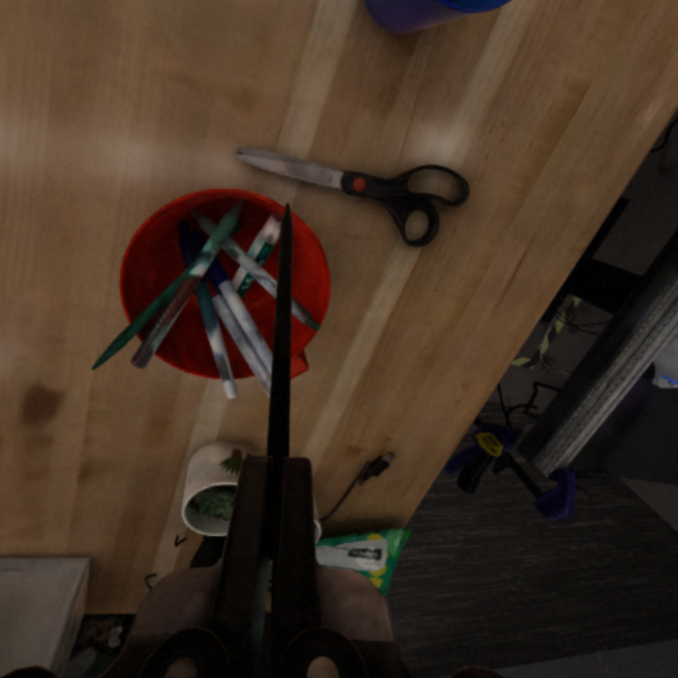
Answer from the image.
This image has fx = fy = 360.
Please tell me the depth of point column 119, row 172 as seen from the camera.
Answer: ~239mm
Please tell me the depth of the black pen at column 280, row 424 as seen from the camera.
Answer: ~103mm
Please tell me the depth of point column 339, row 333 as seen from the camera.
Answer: ~369mm
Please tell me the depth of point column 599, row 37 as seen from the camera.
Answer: ~281mm
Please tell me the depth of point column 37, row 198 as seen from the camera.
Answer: ~233mm
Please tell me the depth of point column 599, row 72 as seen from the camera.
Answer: ~296mm
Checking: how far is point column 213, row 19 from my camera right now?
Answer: ~206mm
